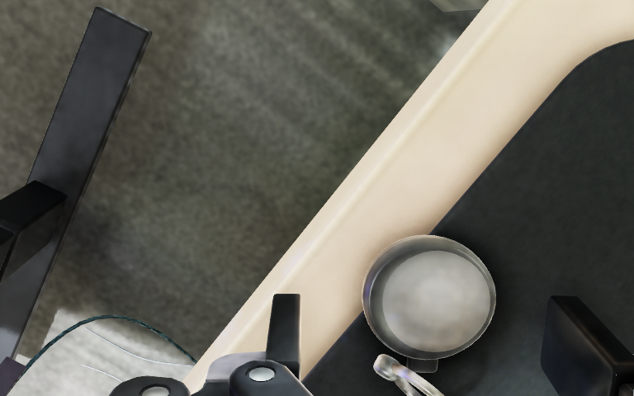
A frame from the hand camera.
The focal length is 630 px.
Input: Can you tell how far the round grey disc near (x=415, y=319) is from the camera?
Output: 176 mm.
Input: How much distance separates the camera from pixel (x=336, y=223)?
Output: 183 mm.
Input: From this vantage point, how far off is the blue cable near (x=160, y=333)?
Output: 836 mm.
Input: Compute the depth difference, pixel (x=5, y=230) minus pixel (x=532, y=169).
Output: 545 mm.
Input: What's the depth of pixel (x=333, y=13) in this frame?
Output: 887 mm.
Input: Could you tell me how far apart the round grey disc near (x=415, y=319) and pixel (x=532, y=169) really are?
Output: 53 mm.
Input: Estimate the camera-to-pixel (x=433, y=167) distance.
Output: 178 mm.
